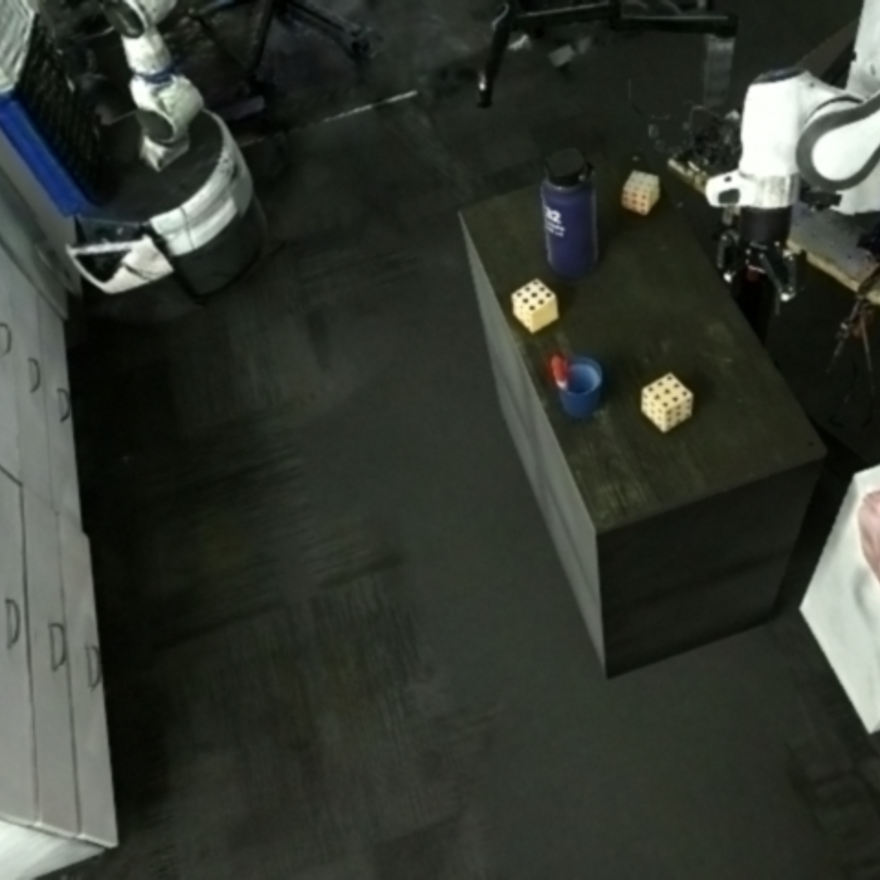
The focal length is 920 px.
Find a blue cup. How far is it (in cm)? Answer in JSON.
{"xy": [589, 376], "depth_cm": 153.0}
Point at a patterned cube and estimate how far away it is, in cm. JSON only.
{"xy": [532, 301], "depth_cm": 161.0}
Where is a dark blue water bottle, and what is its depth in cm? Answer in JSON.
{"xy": [569, 215], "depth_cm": 156.9}
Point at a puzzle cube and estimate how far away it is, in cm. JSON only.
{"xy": [675, 396], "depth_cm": 146.6}
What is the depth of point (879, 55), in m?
1.333
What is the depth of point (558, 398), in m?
1.566
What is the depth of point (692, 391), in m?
1.537
